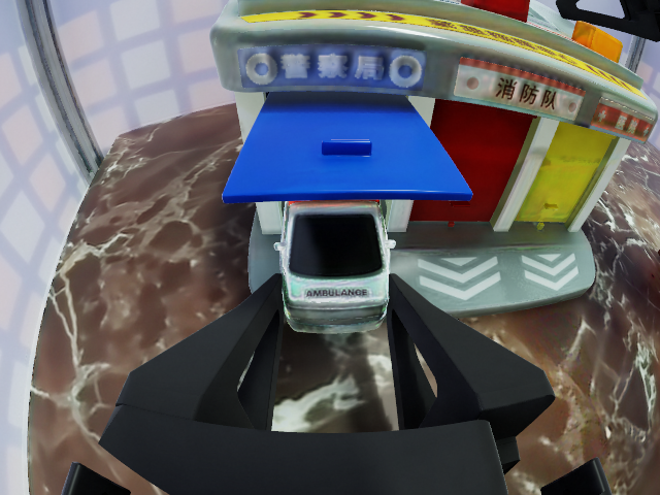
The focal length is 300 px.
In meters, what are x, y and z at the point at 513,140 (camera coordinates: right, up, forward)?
(0.092, 0.054, 0.126)

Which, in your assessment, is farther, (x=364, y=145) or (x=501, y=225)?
(x=501, y=225)

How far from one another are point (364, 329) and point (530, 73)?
119 millimetres

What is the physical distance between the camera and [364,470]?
0.037 metres

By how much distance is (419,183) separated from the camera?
6.2 cm

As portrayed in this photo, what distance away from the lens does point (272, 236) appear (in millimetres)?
167

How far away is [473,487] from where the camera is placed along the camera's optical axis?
31mm

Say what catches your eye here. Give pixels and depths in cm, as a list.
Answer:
- white ambulance (339,258): 11.3 cm

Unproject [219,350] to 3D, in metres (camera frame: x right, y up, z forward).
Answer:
(-0.024, -0.022, 0.060)

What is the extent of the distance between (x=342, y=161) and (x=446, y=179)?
2.4cm

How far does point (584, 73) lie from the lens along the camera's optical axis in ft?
0.250

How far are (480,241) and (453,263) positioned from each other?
0.025 meters

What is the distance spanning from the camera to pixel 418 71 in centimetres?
8.2

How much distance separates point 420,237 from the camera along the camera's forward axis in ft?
0.545

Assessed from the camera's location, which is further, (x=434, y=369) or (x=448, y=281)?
(x=448, y=281)

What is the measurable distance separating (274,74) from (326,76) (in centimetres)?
1.7

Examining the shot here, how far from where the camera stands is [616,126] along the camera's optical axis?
8.7 cm

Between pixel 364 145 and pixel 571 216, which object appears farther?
pixel 571 216
